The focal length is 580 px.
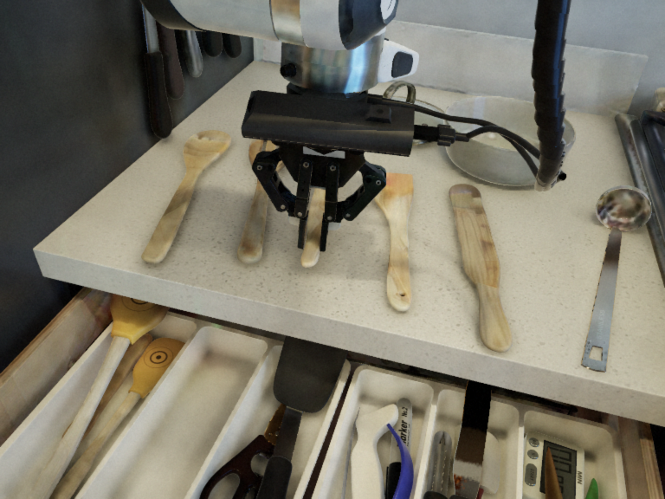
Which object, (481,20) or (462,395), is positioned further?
(481,20)

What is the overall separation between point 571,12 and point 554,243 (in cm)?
46.9

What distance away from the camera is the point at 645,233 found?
707mm

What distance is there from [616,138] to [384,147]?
635 millimetres

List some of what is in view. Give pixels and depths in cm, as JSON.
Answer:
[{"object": "steel ladle", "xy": [617, 217], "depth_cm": 71.8}, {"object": "wide wooden spatula", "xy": [472, 229], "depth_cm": 67.4}, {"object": "cleaver", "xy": [192, 64], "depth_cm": 84.4}, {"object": "black spatula", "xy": [300, 370], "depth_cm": 65.2}, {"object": "silicone utensil", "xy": [123, 310], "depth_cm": 68.8}, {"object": "wooden spoon", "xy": [213, 145], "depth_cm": 81.1}]

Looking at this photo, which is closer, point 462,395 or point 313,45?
point 313,45

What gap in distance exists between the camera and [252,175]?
76.3 centimetres

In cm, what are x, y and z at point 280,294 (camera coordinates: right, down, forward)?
(-5.2, 4.6, 58.0)

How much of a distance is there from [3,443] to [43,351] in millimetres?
97

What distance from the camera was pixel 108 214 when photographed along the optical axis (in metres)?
0.67

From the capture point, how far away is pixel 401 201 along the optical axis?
0.72 m

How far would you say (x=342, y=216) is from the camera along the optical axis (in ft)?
1.92

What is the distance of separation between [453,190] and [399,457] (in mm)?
340

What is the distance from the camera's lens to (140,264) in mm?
605

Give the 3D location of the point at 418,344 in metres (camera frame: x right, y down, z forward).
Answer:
(0.081, 0.089, 0.546)

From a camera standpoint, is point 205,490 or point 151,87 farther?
point 151,87

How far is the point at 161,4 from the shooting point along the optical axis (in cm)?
38.6

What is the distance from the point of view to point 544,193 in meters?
0.77
